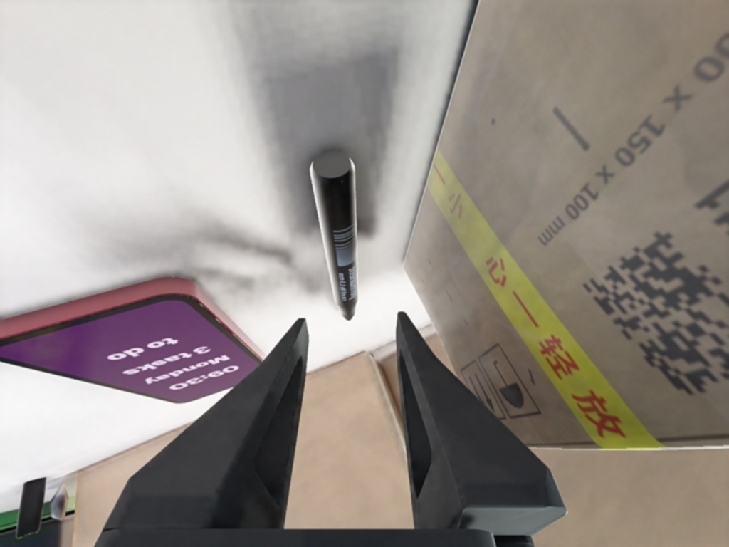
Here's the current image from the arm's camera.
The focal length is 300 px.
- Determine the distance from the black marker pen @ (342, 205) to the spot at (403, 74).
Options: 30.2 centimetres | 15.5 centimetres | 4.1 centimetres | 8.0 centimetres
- 4.1 centimetres
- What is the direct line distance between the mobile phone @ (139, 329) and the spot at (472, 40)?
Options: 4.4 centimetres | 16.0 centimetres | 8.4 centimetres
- 16.0 centimetres
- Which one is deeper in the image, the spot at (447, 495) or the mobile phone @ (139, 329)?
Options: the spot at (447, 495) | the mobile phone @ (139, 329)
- the mobile phone @ (139, 329)
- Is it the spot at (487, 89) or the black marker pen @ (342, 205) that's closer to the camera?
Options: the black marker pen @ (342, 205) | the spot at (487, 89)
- the spot at (487, 89)
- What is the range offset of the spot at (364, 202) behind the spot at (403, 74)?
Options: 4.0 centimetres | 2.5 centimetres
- 4.0 centimetres
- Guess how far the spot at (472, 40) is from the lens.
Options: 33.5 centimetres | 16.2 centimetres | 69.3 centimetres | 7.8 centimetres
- 7.8 centimetres
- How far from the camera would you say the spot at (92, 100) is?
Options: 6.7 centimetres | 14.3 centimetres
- 6.7 centimetres
